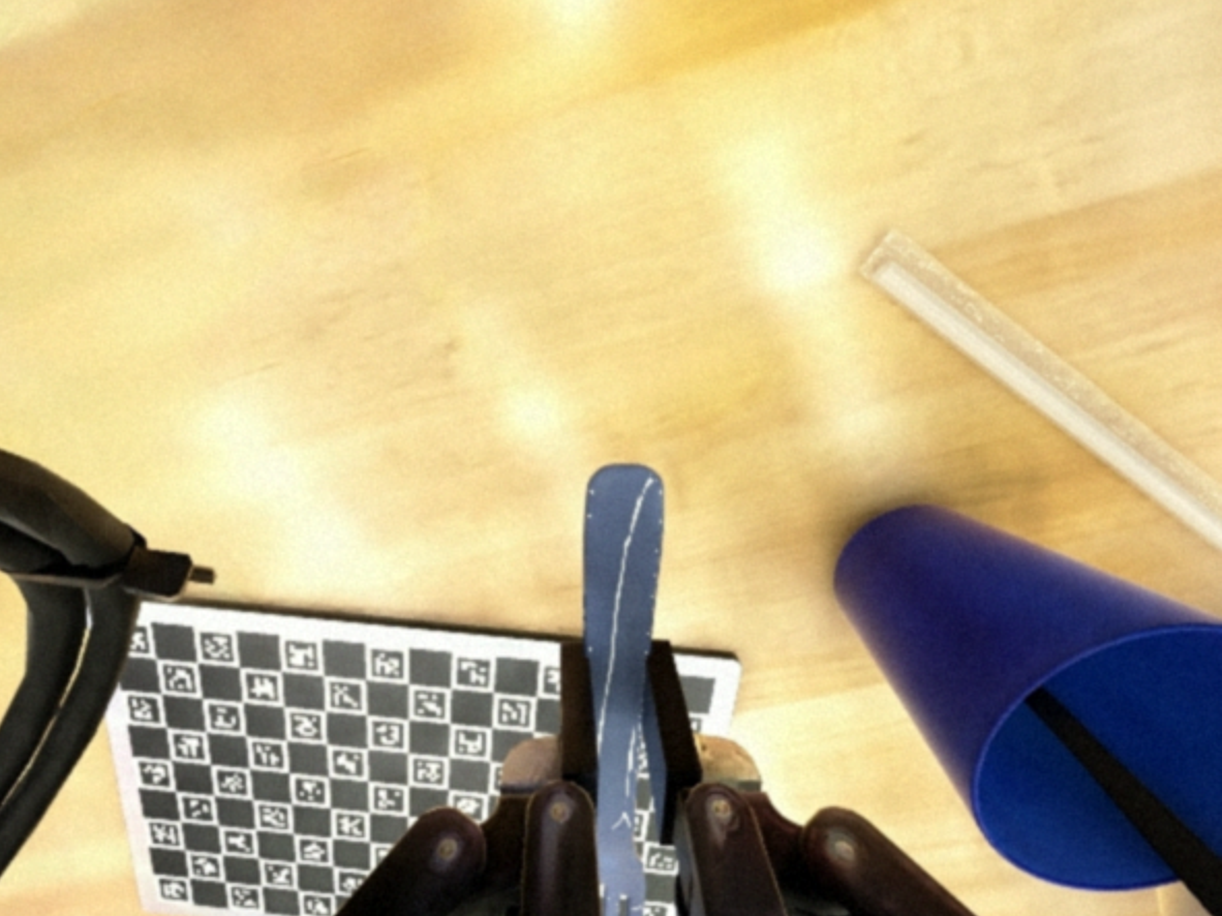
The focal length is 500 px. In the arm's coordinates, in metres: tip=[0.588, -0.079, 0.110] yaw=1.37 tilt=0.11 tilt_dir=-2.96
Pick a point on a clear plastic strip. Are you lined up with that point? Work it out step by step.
Clear plastic strip: pixel (1092, 418)
Going straight down, the gripper lands at: (601, 532)
Offset right in the image ≈ 0.183 m
Offset up in the image ≈ 0.055 m
Image right, in the arm's axes = (cos(yaw), sin(yaw)) = (cos(1.37), sin(1.37)) = (0.199, 0.980)
Image up, in the arm's axes = (-sin(yaw), cos(yaw)) = (-0.980, 0.199)
Move = offset right * image right + offset up * image up = 0.183 * (0.199, 0.980) + 0.055 * (-0.980, 0.199) = (-0.017, 0.190) m
New position = tip + move = (0.588, -0.079) + (-0.017, 0.190) = (0.571, 0.111) m
Distance to move = sqrt((-0.017)^2 + 0.190^2) = 0.191 m
Lined up (within 0.02 m)? 0.191 >= 0.02, so no
